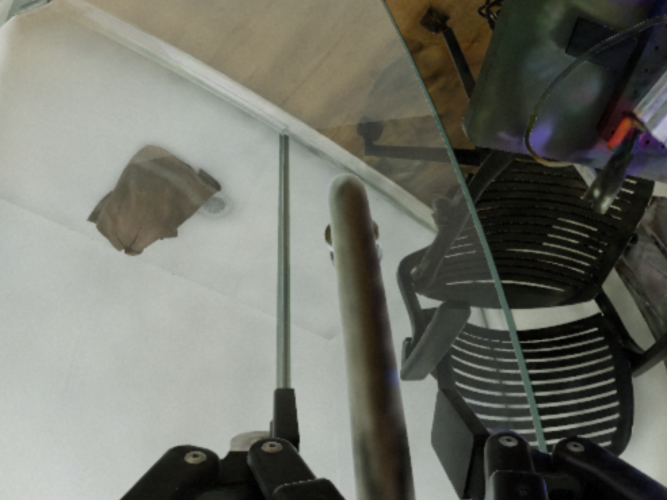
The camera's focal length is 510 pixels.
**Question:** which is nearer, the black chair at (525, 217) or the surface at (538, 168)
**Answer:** The surface at (538, 168)

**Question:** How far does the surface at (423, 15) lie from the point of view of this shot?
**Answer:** 42.4 in

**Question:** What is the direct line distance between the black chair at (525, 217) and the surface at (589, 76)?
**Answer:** 22.7 in

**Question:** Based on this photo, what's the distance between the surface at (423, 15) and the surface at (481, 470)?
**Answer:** 44.9 in

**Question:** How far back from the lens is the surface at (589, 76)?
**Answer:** 16.6 in

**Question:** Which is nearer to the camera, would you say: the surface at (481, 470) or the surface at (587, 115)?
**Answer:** The surface at (481, 470)

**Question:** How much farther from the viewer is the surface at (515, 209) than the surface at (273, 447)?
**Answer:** 32.8 in

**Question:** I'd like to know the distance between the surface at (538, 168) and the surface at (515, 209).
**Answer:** 4.8 in

